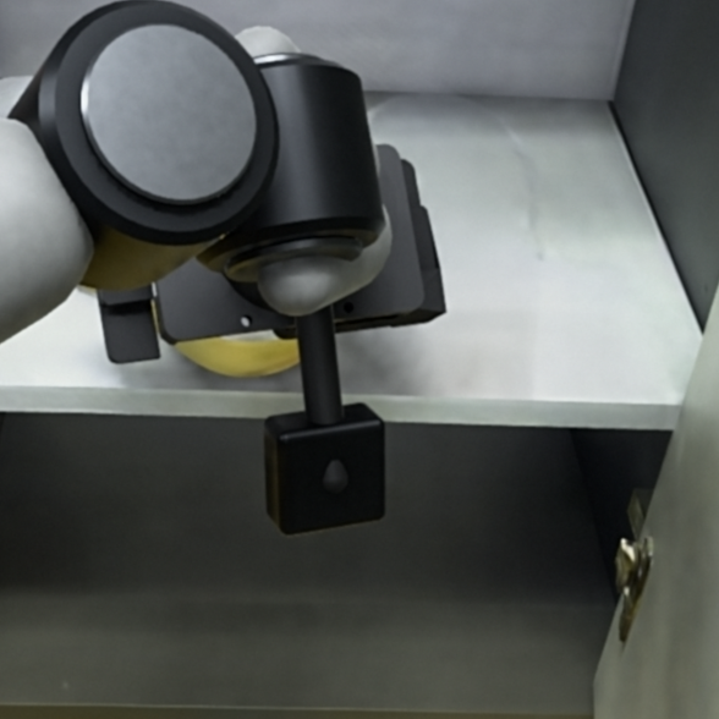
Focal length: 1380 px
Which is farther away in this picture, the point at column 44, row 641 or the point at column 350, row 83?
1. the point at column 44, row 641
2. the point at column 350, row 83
1. the point at column 44, row 641

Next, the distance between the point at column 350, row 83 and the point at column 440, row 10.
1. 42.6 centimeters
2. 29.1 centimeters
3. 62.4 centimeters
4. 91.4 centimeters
1. 42.6 centimeters

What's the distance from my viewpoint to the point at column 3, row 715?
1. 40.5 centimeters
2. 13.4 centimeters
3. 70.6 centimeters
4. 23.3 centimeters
3. 70.6 centimeters

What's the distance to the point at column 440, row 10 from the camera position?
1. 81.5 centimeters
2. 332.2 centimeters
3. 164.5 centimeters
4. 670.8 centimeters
1. 81.5 centimeters

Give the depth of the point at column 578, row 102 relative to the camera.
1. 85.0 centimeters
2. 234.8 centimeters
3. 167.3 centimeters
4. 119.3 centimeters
1. 85.0 centimeters

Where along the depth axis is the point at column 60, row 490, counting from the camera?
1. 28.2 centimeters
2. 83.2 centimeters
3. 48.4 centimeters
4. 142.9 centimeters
2. 83.2 centimeters

